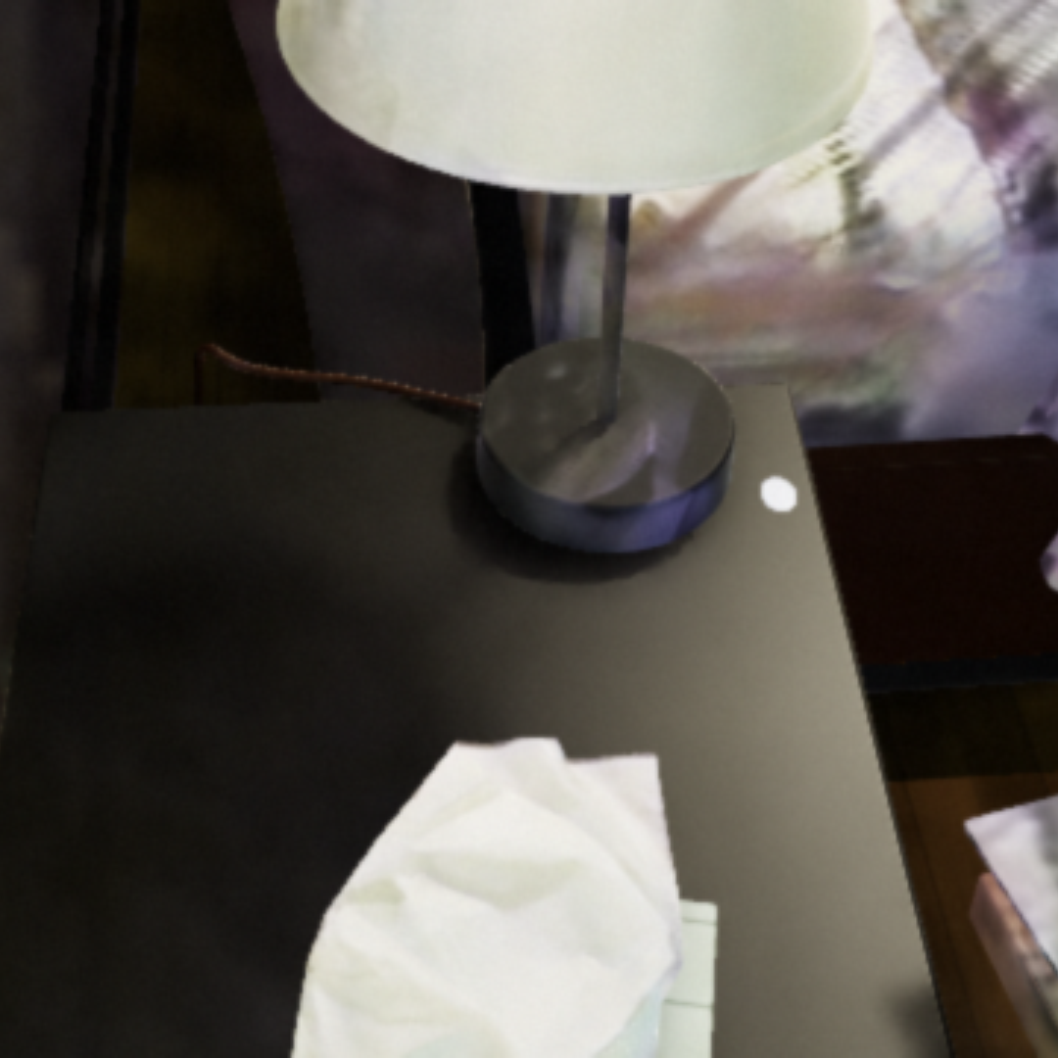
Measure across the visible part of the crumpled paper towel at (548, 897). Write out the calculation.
Real size ≈ 10.3 cm
Edges: (338, 897), (678, 897)
Apparent size = 678 - 338 = 340 px
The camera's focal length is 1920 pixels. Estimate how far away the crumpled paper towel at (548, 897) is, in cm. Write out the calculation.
Distance from the camera = focal length * real size / apparent size = 1920 * 10.3 / 340 = 58.2 cm
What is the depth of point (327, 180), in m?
0.99
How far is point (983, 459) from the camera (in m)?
1.18
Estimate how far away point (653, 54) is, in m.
0.63
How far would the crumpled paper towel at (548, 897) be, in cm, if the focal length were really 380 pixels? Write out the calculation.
Distance from the camera = focal length * real size / apparent size = 380 * 10.3 / 340 = 11.5 cm
